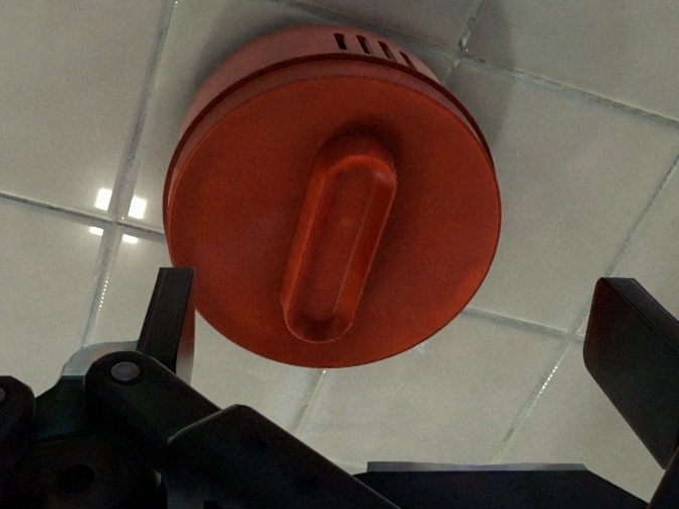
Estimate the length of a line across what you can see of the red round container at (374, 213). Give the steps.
Actual size ≈ 11.9 cm
Endpoints: (176, 148), (495, 253)
Size in the image = √((495 − 176)² + (253 − 148)²) = 336 px
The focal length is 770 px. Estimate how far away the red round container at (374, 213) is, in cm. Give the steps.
Depth = focal length × actual size ÷ size in the image = 770 × 11.9 ÷ 336 = 27.3 cm
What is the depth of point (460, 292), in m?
0.284
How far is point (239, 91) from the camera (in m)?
0.253
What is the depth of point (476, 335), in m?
0.370
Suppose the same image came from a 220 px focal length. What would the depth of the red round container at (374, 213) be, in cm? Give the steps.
Depth = focal length × actual size ÷ size in the image = 220 × 11.9 ÷ 336 = 7.8 cm
